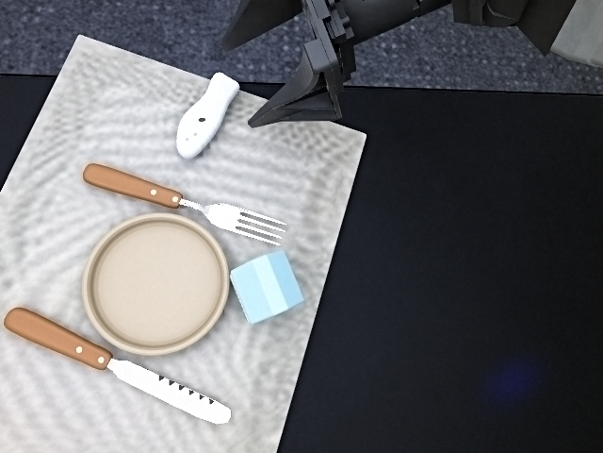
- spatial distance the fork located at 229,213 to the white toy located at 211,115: 9.6 cm
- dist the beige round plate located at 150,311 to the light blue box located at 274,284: 12.6 cm
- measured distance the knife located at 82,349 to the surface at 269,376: 16.1 cm
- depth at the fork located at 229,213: 41.0 cm
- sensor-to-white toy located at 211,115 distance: 41.3 cm
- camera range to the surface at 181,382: 37.7 cm
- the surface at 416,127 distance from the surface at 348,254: 16.2 cm
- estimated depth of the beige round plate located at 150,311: 37.9 cm
